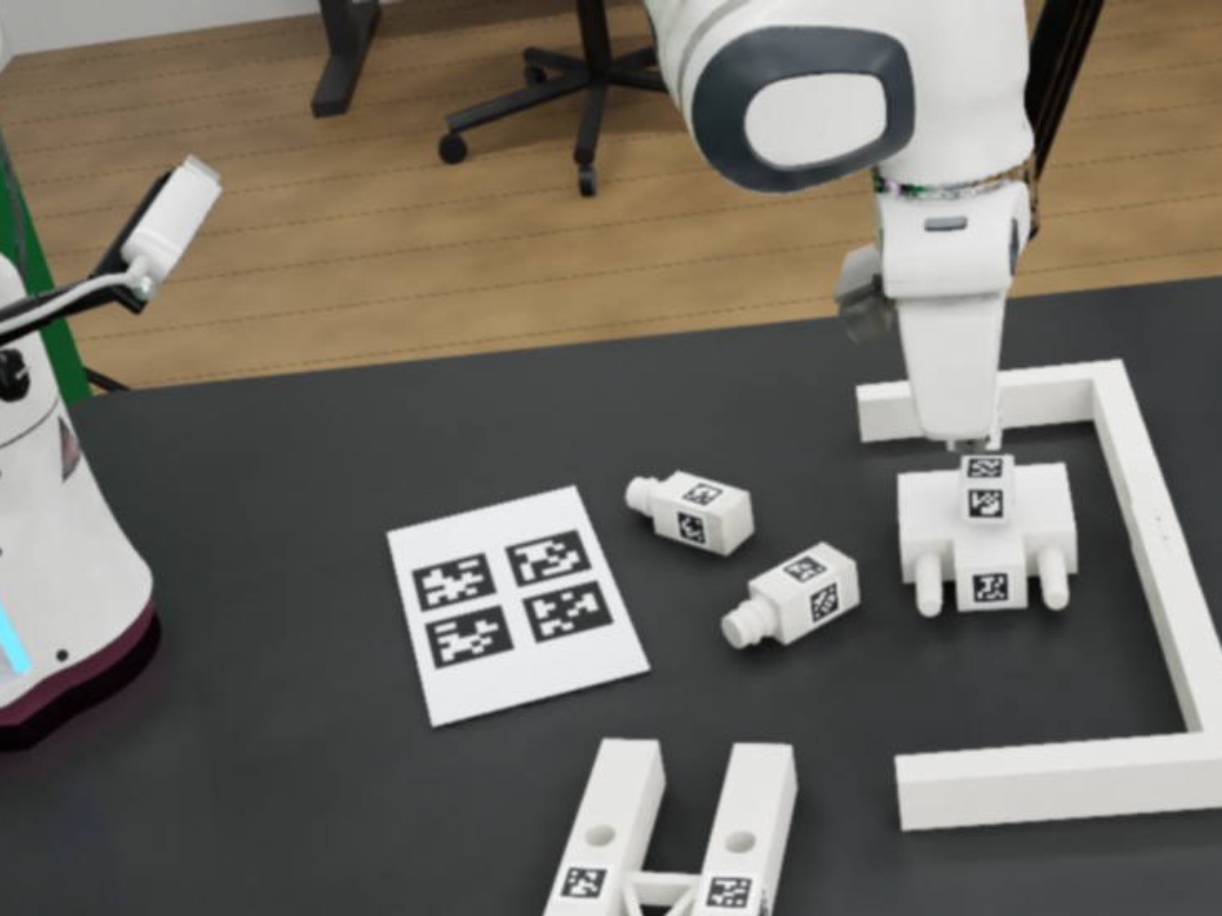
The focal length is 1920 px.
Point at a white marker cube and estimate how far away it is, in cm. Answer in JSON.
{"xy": [985, 474], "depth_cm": 110.1}
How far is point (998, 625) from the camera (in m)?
1.08
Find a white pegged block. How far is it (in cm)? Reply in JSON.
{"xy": [988, 549], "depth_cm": 109.2}
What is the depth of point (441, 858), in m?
0.99
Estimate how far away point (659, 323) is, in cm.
304.0
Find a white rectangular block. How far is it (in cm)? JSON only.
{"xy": [833, 592], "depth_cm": 110.1}
